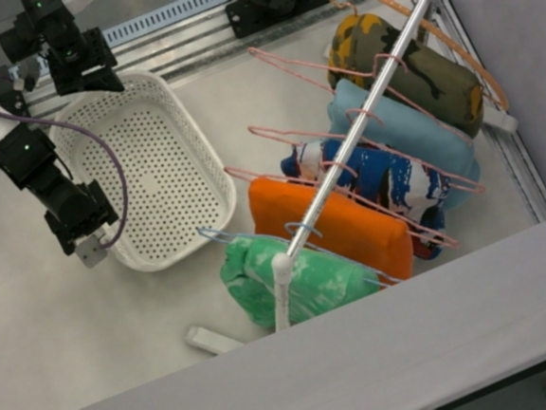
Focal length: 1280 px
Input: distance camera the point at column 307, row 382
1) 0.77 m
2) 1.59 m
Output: 2)
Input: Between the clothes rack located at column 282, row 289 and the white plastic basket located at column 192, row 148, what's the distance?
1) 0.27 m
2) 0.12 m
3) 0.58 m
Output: 3)
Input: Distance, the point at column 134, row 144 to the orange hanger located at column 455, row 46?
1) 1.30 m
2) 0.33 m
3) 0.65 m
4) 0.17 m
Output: 3)
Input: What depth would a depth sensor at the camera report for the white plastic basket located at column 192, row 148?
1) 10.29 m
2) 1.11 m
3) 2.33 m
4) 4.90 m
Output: 3)
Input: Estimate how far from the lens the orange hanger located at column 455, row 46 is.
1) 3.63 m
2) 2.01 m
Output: 2)
